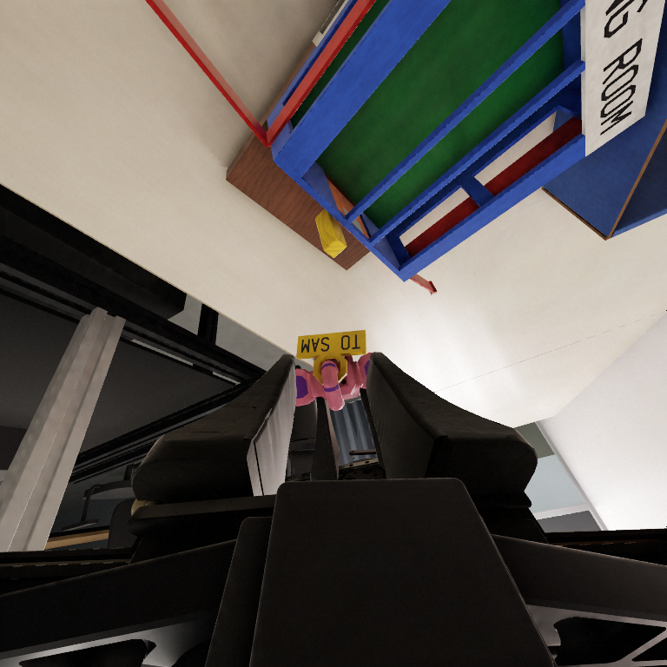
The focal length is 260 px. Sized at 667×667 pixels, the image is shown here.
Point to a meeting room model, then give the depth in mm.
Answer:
(382, 114), 170 mm

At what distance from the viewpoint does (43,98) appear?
145 millimetres

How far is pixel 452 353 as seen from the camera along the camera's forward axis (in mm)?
546

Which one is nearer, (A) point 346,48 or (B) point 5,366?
(A) point 346,48

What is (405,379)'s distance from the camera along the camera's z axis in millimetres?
92

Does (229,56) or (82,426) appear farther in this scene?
(82,426)

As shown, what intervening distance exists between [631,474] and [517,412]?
0.43 metres

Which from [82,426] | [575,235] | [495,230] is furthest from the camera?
[575,235]

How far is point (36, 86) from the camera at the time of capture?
0.463ft

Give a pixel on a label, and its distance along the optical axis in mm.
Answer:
(347,340), 180 mm

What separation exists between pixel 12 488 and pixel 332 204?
11.99 inches

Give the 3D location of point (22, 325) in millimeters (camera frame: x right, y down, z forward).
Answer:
(-342, -9, 286)

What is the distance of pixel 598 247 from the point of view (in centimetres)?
35.2

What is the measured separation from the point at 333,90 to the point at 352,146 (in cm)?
7.6

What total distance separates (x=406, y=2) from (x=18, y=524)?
0.37m

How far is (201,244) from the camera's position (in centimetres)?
23.5

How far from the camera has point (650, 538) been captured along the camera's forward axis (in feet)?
0.20

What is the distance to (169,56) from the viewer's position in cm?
14.2

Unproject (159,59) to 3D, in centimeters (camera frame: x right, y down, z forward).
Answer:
(-9.5, -14.9, 14.2)
